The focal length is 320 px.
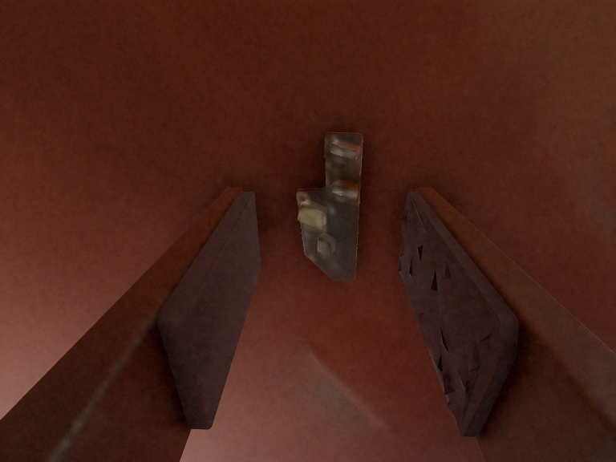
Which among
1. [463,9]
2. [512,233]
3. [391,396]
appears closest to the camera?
[463,9]

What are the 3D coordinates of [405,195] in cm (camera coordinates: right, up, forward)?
(2.5, 0.9, 8.3)

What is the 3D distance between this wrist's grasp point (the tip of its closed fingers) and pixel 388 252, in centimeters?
2.3

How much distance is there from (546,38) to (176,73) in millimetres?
80

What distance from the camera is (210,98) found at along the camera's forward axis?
0.074 metres

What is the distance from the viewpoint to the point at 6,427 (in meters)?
0.024

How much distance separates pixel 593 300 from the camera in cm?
9.5

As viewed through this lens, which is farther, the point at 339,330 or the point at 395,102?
the point at 339,330

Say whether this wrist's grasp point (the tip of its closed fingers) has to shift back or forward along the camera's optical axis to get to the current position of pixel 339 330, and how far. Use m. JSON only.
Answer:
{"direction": "forward", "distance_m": 0.026}

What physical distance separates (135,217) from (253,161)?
3.8 centimetres

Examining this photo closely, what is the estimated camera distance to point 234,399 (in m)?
0.122

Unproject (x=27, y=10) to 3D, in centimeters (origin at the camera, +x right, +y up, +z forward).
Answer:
(-6.0, 4.7, 6.8)

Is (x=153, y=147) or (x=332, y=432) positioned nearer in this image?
(x=153, y=147)

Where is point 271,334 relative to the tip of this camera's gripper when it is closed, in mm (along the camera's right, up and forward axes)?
(-17, -34, 28)

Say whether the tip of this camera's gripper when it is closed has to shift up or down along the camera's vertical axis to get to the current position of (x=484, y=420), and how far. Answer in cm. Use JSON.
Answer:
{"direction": "down", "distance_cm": 2.5}

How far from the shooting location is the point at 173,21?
0.068 meters

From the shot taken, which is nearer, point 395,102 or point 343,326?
point 395,102

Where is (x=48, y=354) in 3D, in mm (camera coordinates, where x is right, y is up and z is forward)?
(-94, -45, 115)

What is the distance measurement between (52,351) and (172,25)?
11.8cm

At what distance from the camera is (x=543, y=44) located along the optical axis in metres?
0.067

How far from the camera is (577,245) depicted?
0.286 feet

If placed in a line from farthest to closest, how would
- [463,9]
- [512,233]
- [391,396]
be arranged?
[391,396]
[512,233]
[463,9]

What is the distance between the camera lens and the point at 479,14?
6.5cm

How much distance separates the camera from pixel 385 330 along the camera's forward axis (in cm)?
10.3

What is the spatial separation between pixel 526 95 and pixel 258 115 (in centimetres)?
6.1

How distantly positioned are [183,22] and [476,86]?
0.066 m

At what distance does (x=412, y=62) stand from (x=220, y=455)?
16.4 cm
